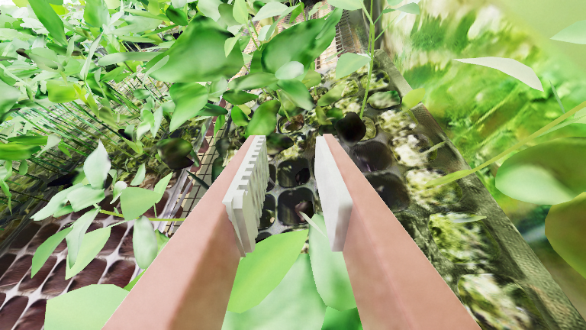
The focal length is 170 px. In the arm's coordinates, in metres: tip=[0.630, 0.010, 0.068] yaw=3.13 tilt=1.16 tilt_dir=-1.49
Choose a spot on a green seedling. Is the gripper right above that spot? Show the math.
Green seedling: at (345, 60)
Going straight down, the gripper lands at: (318, 224)
Offset right in the image ≈ 0.037 m
Offset up in the image ≈ 0.069 m
Image right, in the arm's axes = (cos(yaw), sin(yaw)) = (cos(3.13), sin(3.13)) = (-1.000, 0.012)
Image up, in the arm's axes = (-sin(yaw), cos(yaw)) = (-0.012, -1.000)
Move = offset right × image right + offset up × image up = 0.037 × (-1.000, 0.012) + 0.069 × (-0.012, -1.000) = (-0.038, -0.069) m
Goal = tip + move = (0.630, 0.010) + (-0.038, -0.069) = (0.592, -0.059) m
Length of the move = √((-0.038)² + (-0.069)²) = 0.079 m
Lined up (within 0.02 m)? 0.079 ≥ 0.02, so no
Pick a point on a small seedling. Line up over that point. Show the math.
Small seedling: at (134, 195)
Going straight down, the gripper lands at: (318, 224)
Offset right in the image ≈ -0.101 m
Offset up in the image ≈ -0.001 m
Image right, in the arm's axes = (cos(yaw), sin(yaw)) = (cos(3.13), sin(3.13)) = (-1.000, 0.012)
Image up, in the arm's axes = (-sin(yaw), cos(yaw)) = (-0.012, -1.000)
Move = offset right × image right + offset up × image up = -0.101 × (-1.000, 0.012) + (-0.001) × (-0.012, -1.000) = (0.101, 0.000) m
Goal = tip + move = (0.630, 0.010) + (0.101, 0.000) = (0.731, 0.010) m
Length of the move = √(0.101² + 0.000²) = 0.101 m
Lined up before moving (within 0.02 m)? 0.101 ≥ 0.02, so no
